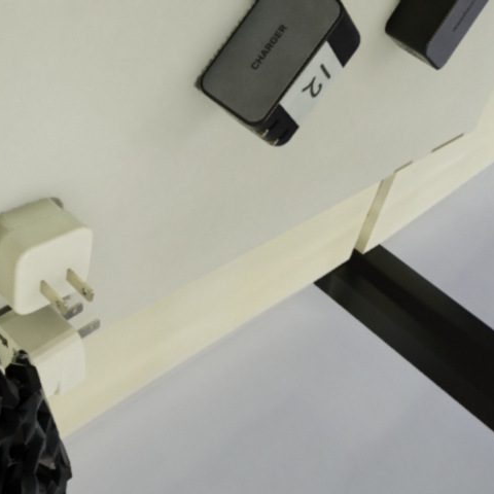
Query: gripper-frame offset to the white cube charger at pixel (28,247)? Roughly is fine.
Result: left 4 in, down 3 in, forward 8 in
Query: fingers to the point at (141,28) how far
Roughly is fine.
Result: 10 in
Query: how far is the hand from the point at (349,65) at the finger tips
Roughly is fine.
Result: 15 in
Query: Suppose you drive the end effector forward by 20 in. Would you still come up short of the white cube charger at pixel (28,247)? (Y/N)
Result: N
